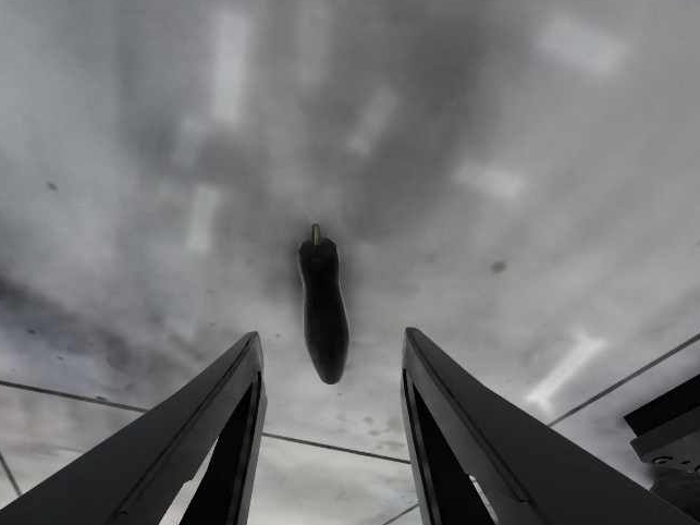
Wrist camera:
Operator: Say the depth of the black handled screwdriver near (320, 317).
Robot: 14.1cm
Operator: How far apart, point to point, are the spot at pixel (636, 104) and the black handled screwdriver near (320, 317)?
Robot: 13.8cm
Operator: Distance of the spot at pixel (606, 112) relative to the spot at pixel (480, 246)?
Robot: 6.2cm
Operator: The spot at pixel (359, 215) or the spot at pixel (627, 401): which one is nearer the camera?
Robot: The spot at pixel (359, 215)
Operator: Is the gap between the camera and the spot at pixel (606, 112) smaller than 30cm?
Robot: Yes
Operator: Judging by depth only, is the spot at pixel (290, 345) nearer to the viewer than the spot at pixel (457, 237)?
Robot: No
